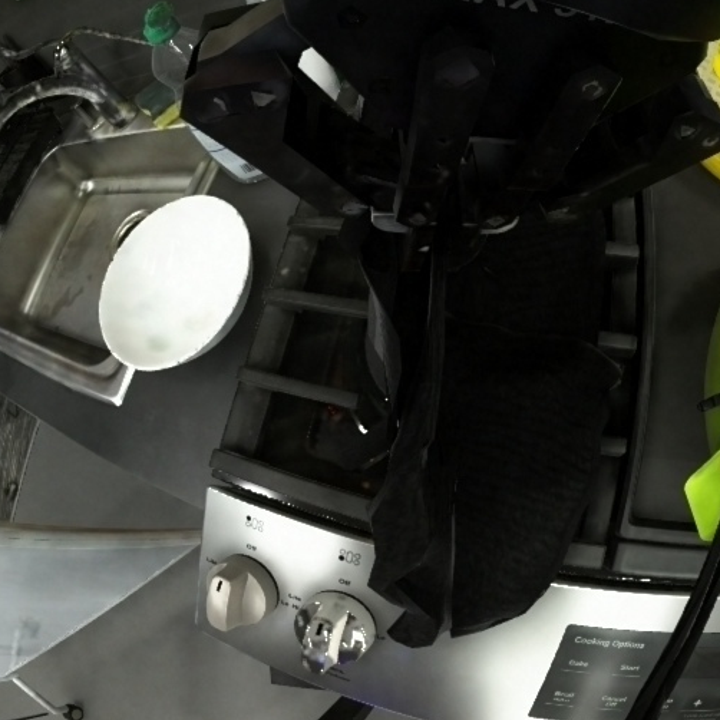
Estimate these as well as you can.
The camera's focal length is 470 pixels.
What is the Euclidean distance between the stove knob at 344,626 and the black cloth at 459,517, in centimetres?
As the crow flies, the stove knob at 344,626 to the black cloth at 459,517 is 10.6 centimetres.
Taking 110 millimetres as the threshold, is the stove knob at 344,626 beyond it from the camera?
yes
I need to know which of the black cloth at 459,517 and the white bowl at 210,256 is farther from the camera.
Of the pair the black cloth at 459,517 and the white bowl at 210,256, the one farther out is the white bowl.
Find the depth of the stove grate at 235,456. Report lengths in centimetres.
The estimated depth of the stove grate at 235,456 from the camera is 29.3 centimetres.
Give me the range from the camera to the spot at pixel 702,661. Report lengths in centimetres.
The camera is separated from the spot at pixel 702,661 by 19.7 centimetres.
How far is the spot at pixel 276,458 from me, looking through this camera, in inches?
From where the picture was taken, the spot at pixel 276,458 is about 13.2 inches away.
